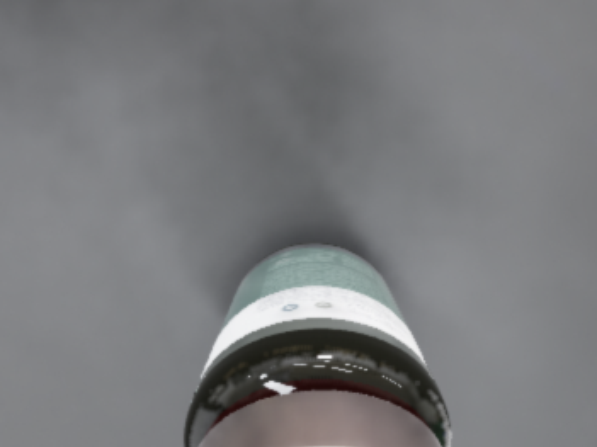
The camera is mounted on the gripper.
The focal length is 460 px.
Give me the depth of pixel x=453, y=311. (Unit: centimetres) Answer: ~18.5 centimetres
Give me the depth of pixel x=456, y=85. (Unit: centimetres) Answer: ~16.5 centimetres
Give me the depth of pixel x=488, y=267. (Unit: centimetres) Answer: ~18.0 centimetres
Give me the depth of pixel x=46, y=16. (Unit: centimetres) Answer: ~16.1 centimetres
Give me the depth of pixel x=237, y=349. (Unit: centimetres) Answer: ~10.1 centimetres
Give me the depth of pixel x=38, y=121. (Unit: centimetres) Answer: ~17.1 centimetres
